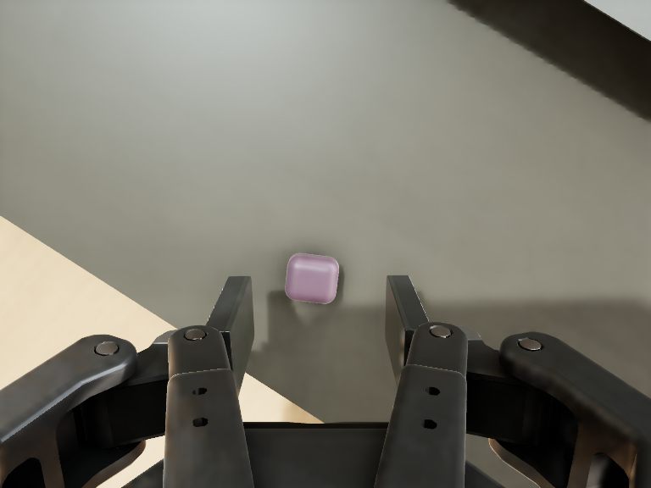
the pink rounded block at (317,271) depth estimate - 7 inches.
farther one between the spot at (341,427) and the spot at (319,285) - The spot at (319,285).
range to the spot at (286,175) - 7 inches.
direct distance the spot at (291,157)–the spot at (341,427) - 4 inches.
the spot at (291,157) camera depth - 7 inches.
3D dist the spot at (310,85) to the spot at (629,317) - 6 inches.
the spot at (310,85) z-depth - 7 inches.
